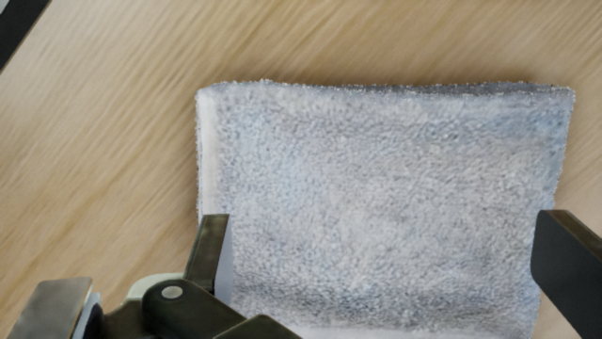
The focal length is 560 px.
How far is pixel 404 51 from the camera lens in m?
0.26

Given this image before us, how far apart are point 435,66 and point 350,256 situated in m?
0.10

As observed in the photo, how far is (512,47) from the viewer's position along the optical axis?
26.6 centimetres

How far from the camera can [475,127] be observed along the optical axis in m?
0.25

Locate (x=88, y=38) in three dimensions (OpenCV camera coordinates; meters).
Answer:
(-0.098, -0.061, 0.258)

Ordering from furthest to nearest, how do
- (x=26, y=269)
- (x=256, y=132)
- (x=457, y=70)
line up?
(x=26, y=269)
(x=457, y=70)
(x=256, y=132)

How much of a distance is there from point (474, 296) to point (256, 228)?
116 millimetres

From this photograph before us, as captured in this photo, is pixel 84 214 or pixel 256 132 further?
pixel 84 214

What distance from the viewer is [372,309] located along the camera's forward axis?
0.932ft

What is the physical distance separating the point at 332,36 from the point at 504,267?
0.14 meters

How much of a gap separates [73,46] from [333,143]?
5.05 inches

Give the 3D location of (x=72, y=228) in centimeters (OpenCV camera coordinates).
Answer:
(-11.8, 3.0, 28.8)

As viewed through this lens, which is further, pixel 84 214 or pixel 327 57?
pixel 84 214

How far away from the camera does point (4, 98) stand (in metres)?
0.27

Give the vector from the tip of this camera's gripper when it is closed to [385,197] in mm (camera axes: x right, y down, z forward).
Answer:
(18, -3, 102)

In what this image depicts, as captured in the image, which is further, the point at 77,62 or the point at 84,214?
the point at 84,214

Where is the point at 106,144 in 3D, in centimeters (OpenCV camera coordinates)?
(-9.5, -1.2, 27.4)

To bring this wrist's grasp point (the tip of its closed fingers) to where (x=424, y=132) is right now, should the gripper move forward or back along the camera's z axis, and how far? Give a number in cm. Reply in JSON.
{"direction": "forward", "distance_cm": 8.1}

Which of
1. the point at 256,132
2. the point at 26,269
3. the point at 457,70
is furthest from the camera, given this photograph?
the point at 26,269

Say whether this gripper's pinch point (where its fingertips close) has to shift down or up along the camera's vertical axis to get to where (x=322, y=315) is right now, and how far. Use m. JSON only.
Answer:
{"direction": "down", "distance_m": 0.058}

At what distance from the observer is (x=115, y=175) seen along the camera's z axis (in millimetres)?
279

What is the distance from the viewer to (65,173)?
0.913ft

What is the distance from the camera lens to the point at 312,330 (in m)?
0.29

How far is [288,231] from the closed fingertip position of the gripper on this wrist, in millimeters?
102

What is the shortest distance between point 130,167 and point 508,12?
19.6 centimetres

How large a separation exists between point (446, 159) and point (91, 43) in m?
0.17

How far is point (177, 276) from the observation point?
0.13 m
